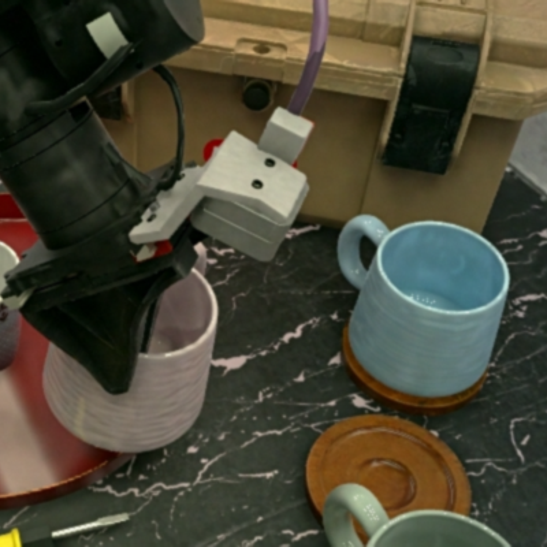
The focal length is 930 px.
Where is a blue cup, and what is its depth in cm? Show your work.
Position in the image: (409, 309)
Edges: (410, 394), (427, 221)
Span in pixels = √((427 - 410)² + (394 - 221)²) = 174 px
Physical span ≈ 12.6 cm
Distance from the camera = focal length × physical span / span in pixels = 930 × 12.6 / 174 = 67.3 cm
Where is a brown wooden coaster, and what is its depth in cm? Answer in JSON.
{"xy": [357, 374], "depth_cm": 68.8}
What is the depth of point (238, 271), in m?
0.78
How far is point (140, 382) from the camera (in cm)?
52.5
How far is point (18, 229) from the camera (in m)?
0.81
